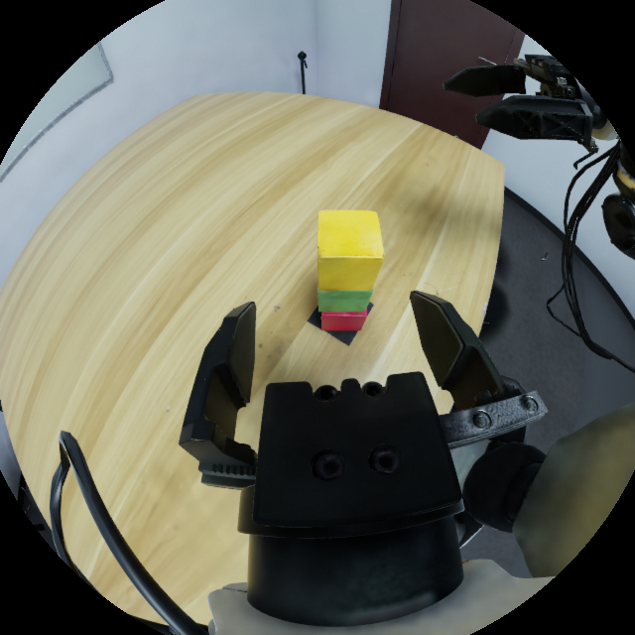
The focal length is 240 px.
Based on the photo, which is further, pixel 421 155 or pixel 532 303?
pixel 532 303

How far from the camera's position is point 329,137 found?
38.8 centimetres

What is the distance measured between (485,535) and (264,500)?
1.46 meters

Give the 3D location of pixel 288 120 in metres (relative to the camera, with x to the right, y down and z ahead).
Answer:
(-0.068, -0.456, 0.430)

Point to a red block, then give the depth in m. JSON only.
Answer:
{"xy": [348, 317], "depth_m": 0.206}

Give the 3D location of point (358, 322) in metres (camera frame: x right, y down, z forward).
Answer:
(0.037, 0.005, 0.217)

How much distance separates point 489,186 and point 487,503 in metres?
0.54

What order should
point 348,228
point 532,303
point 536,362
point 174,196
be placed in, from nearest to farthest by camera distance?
point 348,228, point 174,196, point 536,362, point 532,303

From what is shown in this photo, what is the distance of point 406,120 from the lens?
44.0 cm

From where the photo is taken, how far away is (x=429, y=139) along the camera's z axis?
1.316 ft

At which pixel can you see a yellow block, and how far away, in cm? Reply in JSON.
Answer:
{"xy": [354, 243], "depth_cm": 13.2}

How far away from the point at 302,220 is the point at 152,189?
336 millimetres

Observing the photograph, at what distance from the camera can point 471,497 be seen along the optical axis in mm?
231

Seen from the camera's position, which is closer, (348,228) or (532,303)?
(348,228)

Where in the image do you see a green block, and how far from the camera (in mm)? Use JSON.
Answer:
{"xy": [357, 301], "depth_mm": 182}

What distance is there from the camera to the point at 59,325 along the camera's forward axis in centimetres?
24.8

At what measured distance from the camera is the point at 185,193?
1.096 feet

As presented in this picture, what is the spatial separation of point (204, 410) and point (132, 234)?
1.326 ft

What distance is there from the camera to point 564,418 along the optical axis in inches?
31.82

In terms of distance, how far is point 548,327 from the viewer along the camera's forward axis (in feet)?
3.35
